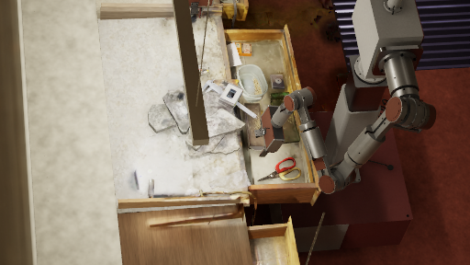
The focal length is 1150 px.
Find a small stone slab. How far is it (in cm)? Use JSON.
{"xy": [163, 119], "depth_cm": 443.3}
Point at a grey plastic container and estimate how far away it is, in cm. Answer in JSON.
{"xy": [247, 78], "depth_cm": 473.9}
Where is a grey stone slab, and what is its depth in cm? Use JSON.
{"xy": [227, 146], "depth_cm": 440.5}
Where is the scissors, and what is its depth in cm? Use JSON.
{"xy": [273, 175], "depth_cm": 451.9}
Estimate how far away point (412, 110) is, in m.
3.98
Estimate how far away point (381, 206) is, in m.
5.08
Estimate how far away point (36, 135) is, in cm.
436.3
